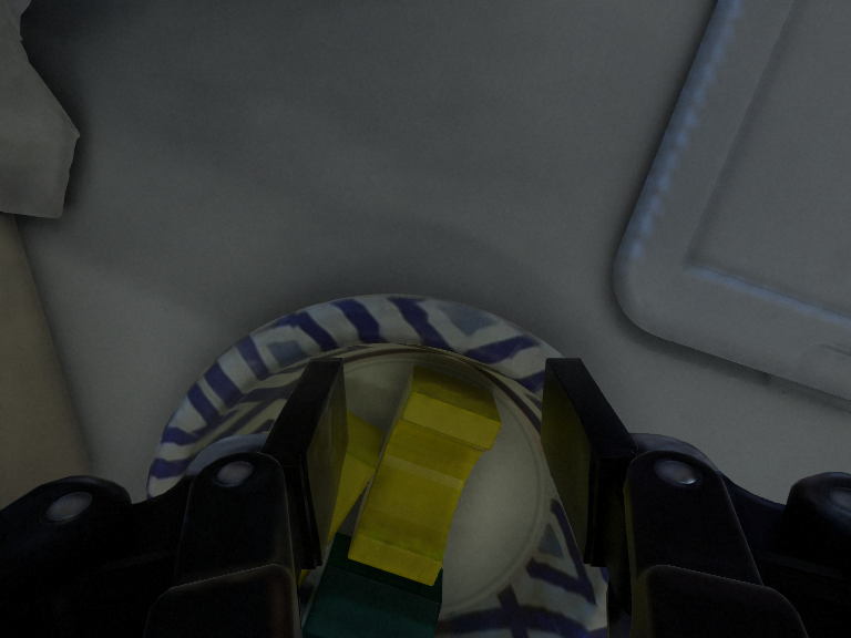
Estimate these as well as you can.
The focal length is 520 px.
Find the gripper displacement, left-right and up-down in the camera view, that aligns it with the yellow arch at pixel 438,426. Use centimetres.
The offset is 0.0 cm to the left and 2.8 cm down.
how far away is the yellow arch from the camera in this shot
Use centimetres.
Roughly 15.3 cm.
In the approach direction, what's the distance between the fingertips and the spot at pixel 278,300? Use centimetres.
Close to 6.7 cm.
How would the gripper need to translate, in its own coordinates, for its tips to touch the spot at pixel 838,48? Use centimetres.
Move the gripper 12.0 cm to the right, 7.8 cm up and 7.1 cm forward.
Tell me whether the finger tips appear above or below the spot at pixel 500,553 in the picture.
In the picture, the finger tips are above the spot at pixel 500,553.
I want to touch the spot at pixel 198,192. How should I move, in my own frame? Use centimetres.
7.9 cm to the left, 3.5 cm up and 7.2 cm forward in the hand's frame.
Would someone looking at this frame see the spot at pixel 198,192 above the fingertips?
Yes.
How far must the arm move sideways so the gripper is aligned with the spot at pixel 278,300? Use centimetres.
5.5 cm to the left, approximately.
